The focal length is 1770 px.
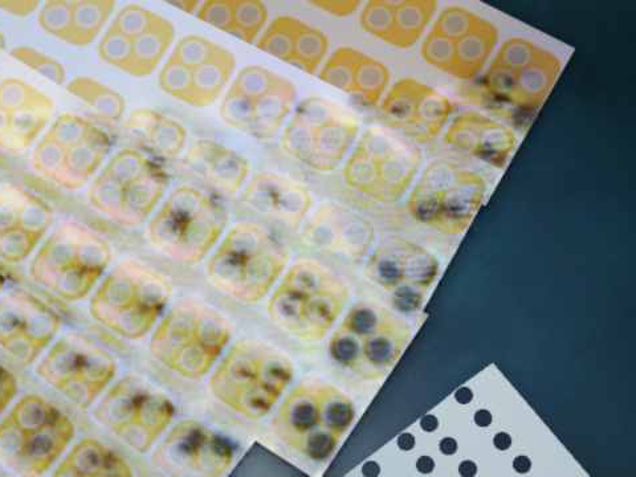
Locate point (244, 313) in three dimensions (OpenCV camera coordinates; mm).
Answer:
(-30, 30, 722)

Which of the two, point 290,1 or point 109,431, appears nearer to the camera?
point 109,431

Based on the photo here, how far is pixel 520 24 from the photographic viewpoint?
758 millimetres

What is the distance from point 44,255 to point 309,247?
0.109 m

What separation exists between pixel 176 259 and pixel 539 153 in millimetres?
158

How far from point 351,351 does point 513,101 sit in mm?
128

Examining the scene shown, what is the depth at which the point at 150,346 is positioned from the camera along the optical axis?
719mm

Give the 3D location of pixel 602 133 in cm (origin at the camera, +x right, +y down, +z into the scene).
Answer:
(12.0, -4.4, 74.5)

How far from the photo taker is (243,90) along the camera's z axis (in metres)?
0.752

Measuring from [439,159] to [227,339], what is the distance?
116 millimetres

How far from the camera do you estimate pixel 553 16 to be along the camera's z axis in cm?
76.2

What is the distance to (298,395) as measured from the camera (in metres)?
0.711

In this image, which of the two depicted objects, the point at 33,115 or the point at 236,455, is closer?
the point at 236,455

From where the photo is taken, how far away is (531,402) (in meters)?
0.711

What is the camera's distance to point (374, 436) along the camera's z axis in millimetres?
709

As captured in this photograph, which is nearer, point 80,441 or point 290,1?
point 80,441

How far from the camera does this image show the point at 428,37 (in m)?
0.757

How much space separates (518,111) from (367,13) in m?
0.078

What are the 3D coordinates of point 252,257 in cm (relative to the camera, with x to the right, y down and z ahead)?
(-2.7, 0.8, 72.9)

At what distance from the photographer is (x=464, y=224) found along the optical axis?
0.731 meters
